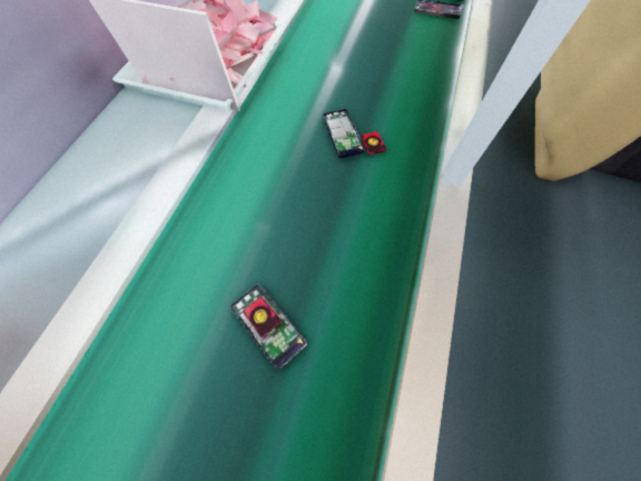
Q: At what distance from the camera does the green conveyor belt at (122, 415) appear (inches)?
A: 14.0 in.
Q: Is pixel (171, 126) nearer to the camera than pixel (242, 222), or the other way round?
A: Pixel (242, 222).
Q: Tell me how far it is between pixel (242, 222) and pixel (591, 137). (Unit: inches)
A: 20.5 in.
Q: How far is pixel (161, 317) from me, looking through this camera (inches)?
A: 15.9 in.
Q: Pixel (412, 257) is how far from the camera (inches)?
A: 16.7 in.
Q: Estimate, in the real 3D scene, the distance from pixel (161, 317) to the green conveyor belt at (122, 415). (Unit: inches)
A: 4.7 in.
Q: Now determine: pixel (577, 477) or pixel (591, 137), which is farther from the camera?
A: Pixel (591, 137).
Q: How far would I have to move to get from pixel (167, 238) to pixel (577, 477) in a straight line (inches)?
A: 24.0 in.
